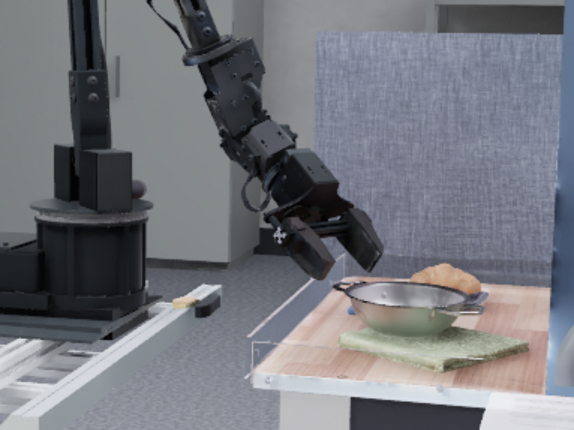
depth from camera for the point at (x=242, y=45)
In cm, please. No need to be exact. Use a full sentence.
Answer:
The camera's distance to the point at (x=242, y=45) comes out to 116 cm.
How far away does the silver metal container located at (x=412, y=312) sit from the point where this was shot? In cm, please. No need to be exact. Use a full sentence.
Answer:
The range from the camera to the silver metal container located at (x=412, y=312) is 101 cm.
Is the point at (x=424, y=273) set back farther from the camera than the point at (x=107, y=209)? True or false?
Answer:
true
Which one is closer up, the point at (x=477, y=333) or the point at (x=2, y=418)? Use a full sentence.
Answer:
Between the point at (x=2, y=418) and the point at (x=477, y=333), the nearer to the camera turns out to be the point at (x=477, y=333).
